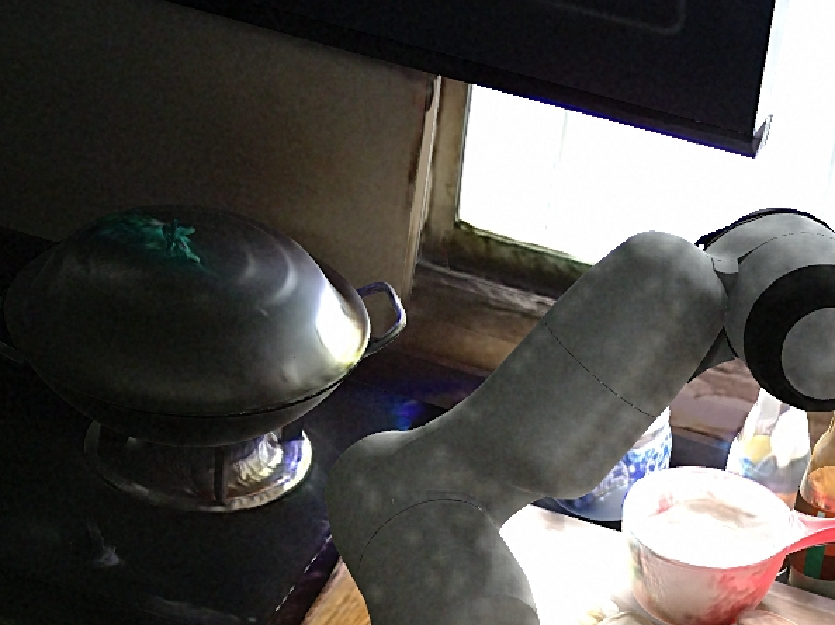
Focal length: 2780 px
Hey, how wide's the wok lid @ (198, 349), in cm? Use a full sentence.
=> The true width of the wok lid @ (198, 349) is 35 centimeters.
